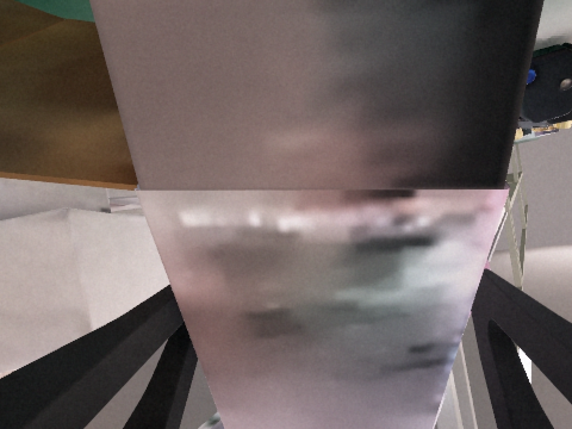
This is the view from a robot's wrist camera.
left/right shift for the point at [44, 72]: 8.4 centimetres left
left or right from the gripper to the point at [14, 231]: Left
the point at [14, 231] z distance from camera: 20.7 centimetres
